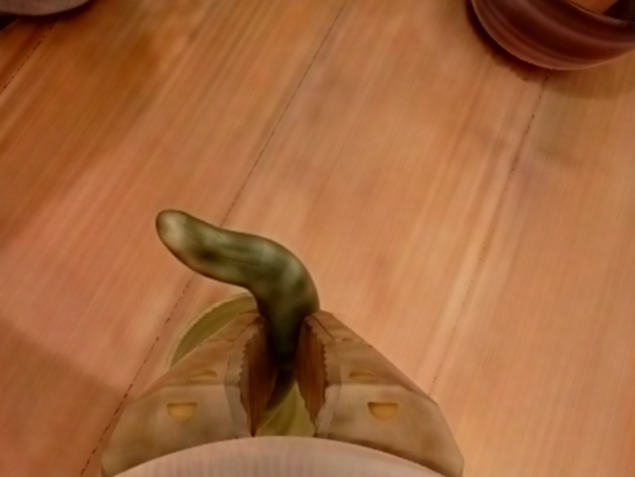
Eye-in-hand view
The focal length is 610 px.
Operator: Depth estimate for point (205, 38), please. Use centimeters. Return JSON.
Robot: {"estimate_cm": 38.5}
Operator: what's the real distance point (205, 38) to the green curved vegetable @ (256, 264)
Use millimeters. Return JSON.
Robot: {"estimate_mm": 250}
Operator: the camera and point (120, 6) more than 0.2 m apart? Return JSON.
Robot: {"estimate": true}
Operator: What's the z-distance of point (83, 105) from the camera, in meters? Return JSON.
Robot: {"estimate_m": 0.354}
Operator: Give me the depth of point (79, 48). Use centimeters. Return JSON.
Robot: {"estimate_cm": 36.5}
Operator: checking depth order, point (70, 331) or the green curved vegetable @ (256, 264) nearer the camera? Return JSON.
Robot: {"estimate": "green curved vegetable @ (256, 264)"}
